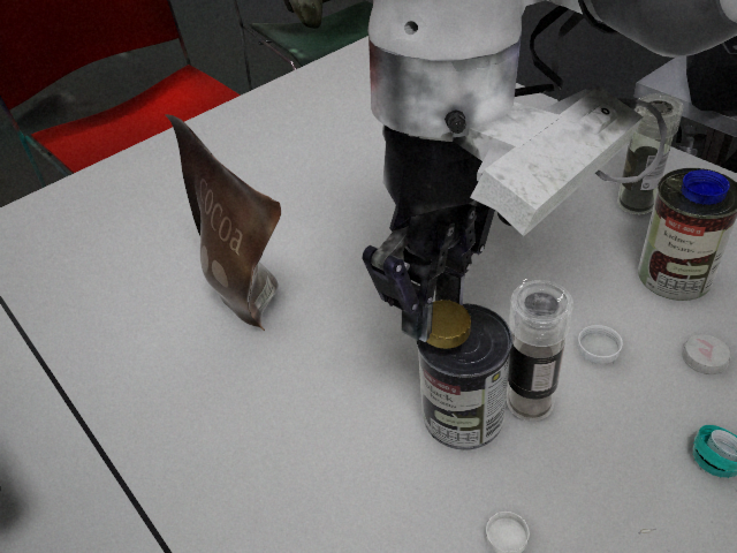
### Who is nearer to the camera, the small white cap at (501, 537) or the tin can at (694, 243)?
The small white cap

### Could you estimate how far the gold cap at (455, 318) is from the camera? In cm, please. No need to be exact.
52 centimeters

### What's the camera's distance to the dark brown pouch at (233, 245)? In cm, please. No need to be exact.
64 centimeters

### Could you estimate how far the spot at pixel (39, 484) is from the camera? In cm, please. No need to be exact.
61 centimeters

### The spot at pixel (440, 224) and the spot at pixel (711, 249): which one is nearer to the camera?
The spot at pixel (440, 224)

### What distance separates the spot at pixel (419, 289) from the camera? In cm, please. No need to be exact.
48 centimeters

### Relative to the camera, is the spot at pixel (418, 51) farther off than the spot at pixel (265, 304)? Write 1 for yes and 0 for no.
0

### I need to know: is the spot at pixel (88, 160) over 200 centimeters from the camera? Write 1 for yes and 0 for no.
0

